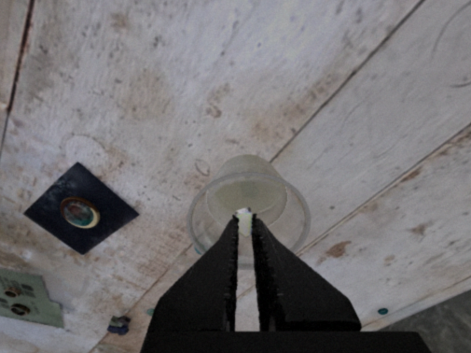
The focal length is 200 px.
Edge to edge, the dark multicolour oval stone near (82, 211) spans 1.2 in.
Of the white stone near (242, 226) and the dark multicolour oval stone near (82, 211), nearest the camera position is the white stone.
